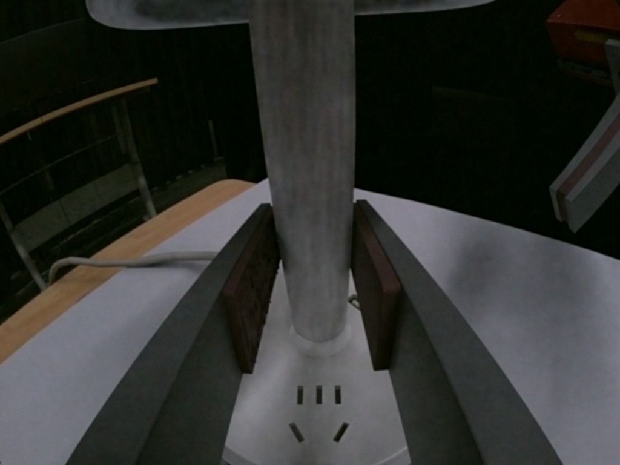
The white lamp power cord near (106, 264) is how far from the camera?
20.4 cm
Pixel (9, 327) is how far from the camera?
16.5 cm
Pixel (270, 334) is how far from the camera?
11.0 cm
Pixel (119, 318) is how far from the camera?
16.0 cm
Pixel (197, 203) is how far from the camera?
34.5 cm
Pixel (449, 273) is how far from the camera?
18.0 cm
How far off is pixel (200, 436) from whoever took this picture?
2.9 cm
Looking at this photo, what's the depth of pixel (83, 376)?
12.0 cm
